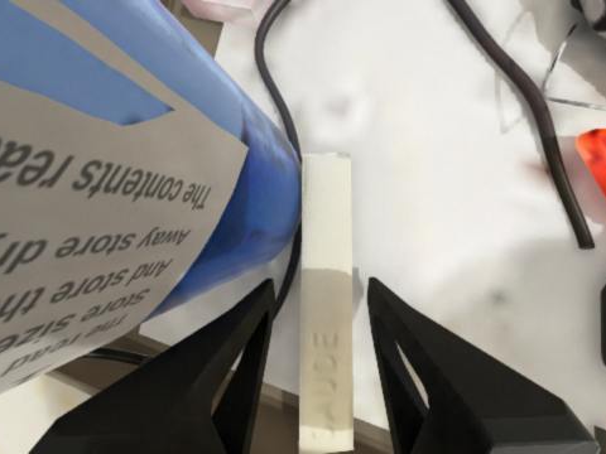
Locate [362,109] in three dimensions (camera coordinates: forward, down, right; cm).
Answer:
(11.9, -6.2, 3.4)

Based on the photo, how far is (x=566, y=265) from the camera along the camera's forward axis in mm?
95

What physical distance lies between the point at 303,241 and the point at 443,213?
72 millimetres

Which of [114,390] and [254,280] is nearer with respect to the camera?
[114,390]

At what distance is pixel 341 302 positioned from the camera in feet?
0.350

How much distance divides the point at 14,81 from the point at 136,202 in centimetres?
1.6

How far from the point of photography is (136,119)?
0.036 meters

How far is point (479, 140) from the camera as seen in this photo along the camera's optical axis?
0.104 m

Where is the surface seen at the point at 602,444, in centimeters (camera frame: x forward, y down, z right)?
(8.7, 9.9, 13.6)

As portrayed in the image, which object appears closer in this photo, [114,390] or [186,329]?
[114,390]

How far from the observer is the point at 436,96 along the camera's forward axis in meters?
0.109

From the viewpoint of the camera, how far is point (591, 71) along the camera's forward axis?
0.090 meters

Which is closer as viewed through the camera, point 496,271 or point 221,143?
point 221,143

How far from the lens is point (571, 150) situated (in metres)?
0.093

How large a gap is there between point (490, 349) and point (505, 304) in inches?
0.96

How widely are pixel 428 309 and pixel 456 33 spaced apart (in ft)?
0.456

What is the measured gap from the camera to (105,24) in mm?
33
